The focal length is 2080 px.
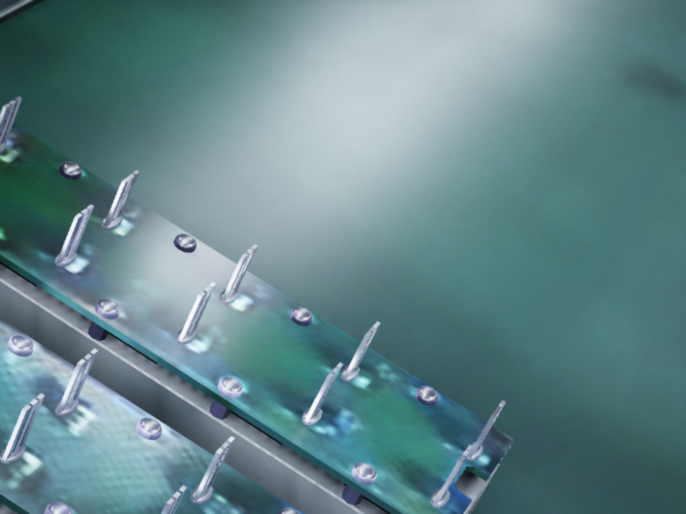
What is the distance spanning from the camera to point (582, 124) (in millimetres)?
638

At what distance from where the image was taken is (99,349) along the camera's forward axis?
0.43m

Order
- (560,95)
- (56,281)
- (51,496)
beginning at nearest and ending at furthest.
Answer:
(51,496) < (56,281) < (560,95)

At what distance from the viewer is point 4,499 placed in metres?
0.37

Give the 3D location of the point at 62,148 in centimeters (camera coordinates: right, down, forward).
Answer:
(-6.9, -2.7, 50.9)

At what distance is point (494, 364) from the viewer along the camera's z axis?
0.52 meters

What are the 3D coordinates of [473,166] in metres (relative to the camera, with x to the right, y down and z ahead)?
(0.037, -0.026, 0.589)

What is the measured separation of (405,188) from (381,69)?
6.0cm

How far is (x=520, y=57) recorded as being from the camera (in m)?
0.66

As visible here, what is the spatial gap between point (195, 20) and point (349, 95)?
49mm

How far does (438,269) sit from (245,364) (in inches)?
4.70

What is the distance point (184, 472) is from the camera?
0.39 m

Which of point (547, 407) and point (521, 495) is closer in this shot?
point (521, 495)

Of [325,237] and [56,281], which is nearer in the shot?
[56,281]

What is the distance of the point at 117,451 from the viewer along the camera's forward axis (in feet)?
1.28

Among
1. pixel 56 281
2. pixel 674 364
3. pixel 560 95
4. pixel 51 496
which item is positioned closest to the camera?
pixel 51 496

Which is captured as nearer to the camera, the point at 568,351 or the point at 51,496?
the point at 51,496

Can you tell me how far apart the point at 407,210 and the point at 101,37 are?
0.10 m

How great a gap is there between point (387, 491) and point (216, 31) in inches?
8.22

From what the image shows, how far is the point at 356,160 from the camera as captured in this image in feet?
1.85

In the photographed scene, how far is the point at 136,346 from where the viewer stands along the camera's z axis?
422mm

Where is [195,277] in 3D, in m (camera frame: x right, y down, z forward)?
(-0.032, 0.005, 0.447)

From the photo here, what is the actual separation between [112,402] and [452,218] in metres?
0.18
